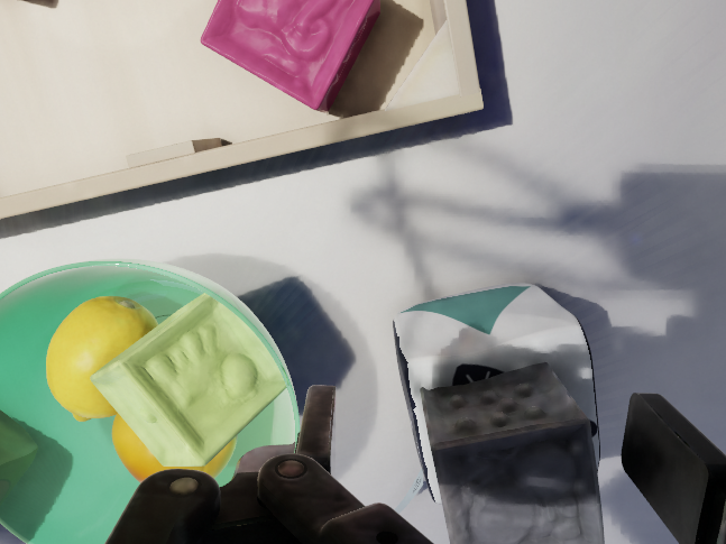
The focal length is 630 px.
[INFO] the spot at <612, 342>–the grey block @ <494, 433> distance (metres): 0.157
[INFO] depth at the spot at <424, 143> (metres): 0.318
[INFO] the grey block @ <494, 433> depth value (metres): 0.212
[INFO] the spot at <635, 402> depth (metres): 0.156
[INFO] sensor-to-spot at <356, 341> distance (metres): 0.342
[INFO] the spot at <612, 342> vs the pink block @ <320, 14> farther: spot at <612, 342>
